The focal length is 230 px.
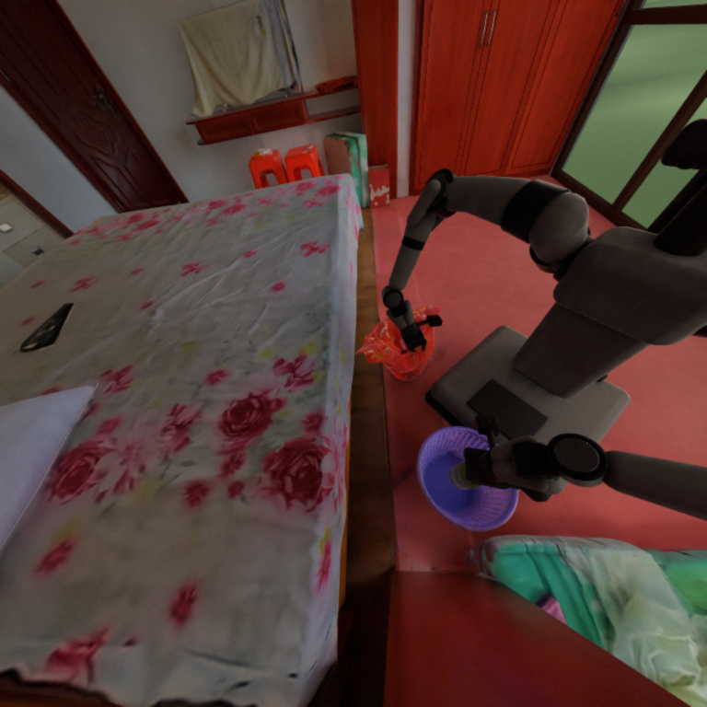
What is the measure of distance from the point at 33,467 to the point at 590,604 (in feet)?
4.614

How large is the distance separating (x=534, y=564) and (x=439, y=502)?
0.908 ft

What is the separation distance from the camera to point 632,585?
604 mm

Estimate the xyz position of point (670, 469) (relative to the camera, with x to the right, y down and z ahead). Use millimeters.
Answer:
(377, 138, 272)

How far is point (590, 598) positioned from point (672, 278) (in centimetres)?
82.1

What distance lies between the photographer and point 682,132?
29.5cm

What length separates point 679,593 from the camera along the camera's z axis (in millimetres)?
589

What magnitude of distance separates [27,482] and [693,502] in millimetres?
1124

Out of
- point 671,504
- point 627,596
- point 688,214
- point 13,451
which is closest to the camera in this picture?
point 671,504

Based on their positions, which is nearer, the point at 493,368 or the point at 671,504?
the point at 671,504

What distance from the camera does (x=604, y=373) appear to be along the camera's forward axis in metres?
0.518

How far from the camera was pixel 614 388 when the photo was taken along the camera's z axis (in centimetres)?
77.1

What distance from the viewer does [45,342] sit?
870 millimetres

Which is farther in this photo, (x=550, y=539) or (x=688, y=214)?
(x=550, y=539)

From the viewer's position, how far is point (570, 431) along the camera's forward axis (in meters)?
0.719

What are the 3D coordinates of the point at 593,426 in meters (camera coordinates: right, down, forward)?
(0.751, 0.229, 0.717)

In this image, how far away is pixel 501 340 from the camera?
94.2cm
